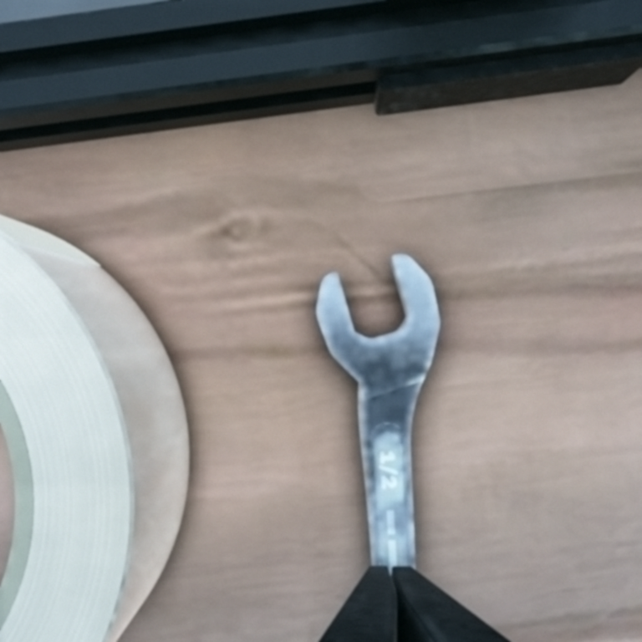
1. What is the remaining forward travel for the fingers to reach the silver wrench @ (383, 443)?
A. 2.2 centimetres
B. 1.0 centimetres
A.
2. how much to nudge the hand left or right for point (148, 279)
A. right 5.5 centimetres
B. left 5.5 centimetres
B.
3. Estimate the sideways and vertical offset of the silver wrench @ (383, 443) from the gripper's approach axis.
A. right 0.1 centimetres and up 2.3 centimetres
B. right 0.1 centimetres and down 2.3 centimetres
A.
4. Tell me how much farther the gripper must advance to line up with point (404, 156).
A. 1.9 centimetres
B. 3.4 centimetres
B.
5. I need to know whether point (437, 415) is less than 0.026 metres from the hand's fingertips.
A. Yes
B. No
B.
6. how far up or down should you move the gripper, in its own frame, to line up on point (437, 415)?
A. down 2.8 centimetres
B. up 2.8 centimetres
B.
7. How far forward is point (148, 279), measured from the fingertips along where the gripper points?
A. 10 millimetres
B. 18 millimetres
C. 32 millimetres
C.
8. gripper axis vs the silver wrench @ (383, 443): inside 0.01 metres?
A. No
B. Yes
A.
